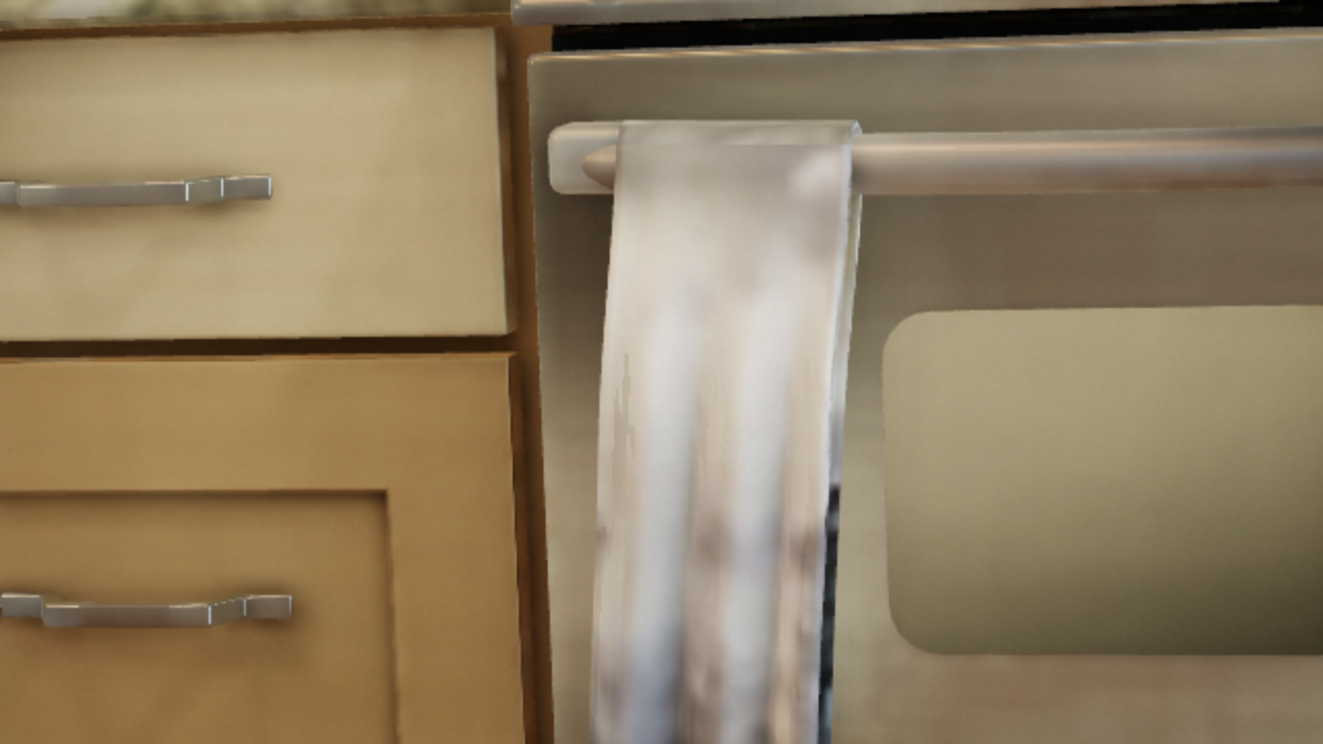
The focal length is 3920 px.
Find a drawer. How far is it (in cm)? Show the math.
Location: (137, 218)
Edges: (254, 33), (258, 338)
Span in the image = √((258 - 254)² + (338 - 33)²) = 305 px
True span ≈ 12.8 cm
Depth = focal length · true span / span in the image = 3920 · 12.8 / 305 = 164.5 cm
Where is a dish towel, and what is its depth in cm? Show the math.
Location: (745, 375)
Edges: (599, 424), (843, 438)
Span in the image = √((843 - 599)² + (438 - 424)²) = 244 px
True span ≈ 9.3 cm
Depth = focal length · true span / span in the image = 3920 · 9.3 / 244 = 149.4 cm
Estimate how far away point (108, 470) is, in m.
1.674
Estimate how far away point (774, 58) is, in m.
1.516
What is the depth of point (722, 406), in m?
1.463
